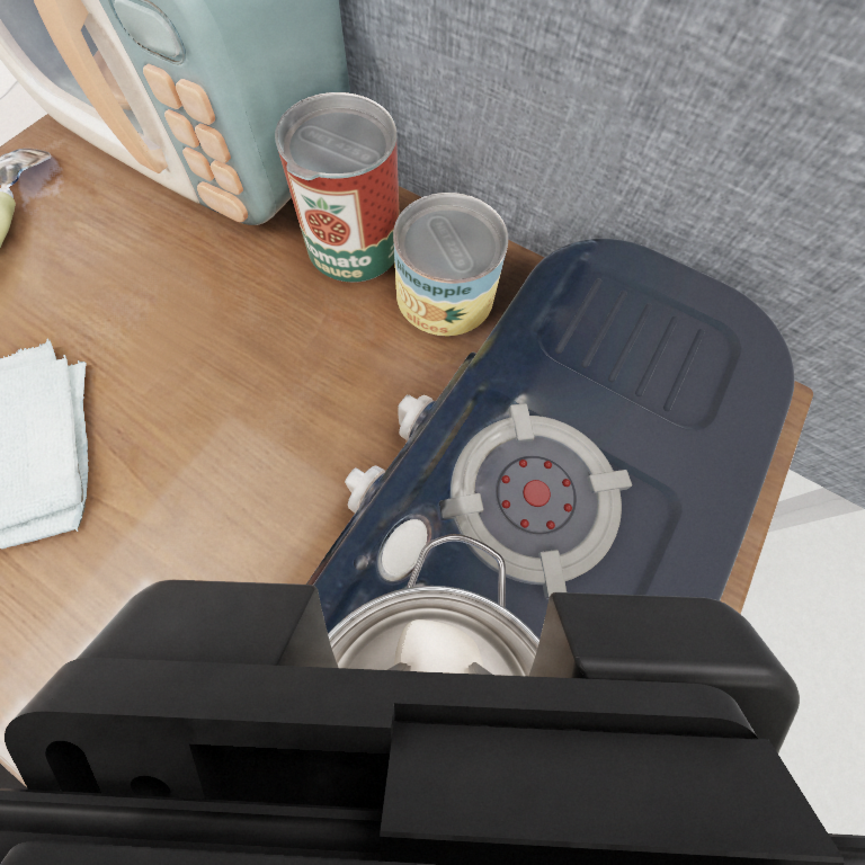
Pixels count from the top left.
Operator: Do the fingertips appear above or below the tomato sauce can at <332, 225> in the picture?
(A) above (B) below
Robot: (B)
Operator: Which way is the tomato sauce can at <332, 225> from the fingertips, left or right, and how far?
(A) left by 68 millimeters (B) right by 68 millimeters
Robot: (A)
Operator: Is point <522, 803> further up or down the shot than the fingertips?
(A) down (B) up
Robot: (A)
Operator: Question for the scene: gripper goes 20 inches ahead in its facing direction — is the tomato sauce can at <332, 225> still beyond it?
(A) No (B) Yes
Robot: (A)
